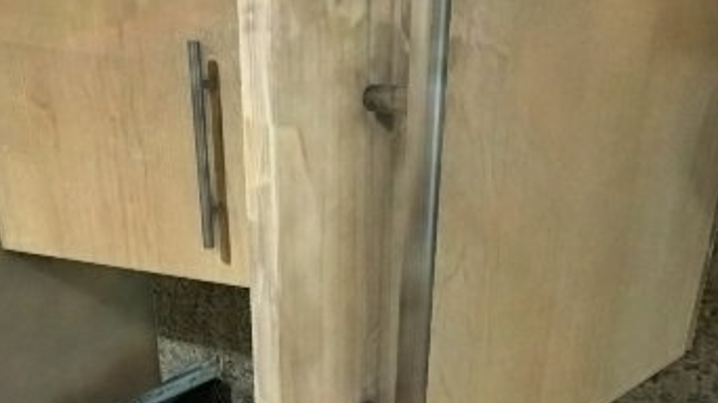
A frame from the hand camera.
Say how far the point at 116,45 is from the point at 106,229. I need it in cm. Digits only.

21.5

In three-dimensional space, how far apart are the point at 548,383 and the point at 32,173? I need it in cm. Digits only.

65.1

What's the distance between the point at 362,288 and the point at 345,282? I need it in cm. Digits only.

1.0

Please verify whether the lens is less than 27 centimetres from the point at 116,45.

nope

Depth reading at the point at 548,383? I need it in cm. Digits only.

34.5

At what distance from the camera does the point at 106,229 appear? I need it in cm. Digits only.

67.5

